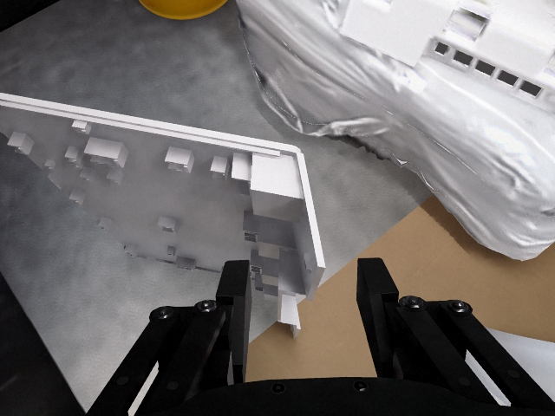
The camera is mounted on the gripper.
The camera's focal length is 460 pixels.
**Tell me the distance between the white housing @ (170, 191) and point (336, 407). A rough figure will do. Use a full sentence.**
Between the white housing @ (170, 191) and point (336, 407), the distance is 16 cm.

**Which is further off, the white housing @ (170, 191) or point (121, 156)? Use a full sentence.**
Of the pair the white housing @ (170, 191) and point (121, 156), the one farther out is the white housing @ (170, 191).

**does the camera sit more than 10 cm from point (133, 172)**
yes

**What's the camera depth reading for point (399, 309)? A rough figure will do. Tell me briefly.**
In camera coordinates, point (399, 309) has a depth of 11 cm.

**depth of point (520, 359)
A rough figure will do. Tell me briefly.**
The camera sees point (520, 359) at a depth of 34 cm.

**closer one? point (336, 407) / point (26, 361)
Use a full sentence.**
Measured from the camera, the closer of point (336, 407) and point (26, 361) is point (336, 407).

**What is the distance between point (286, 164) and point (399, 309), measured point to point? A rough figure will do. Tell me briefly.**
The straight-line distance between point (286, 164) and point (399, 309) is 7 cm.

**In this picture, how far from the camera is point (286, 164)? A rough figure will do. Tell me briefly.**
The camera depth at point (286, 164) is 16 cm.

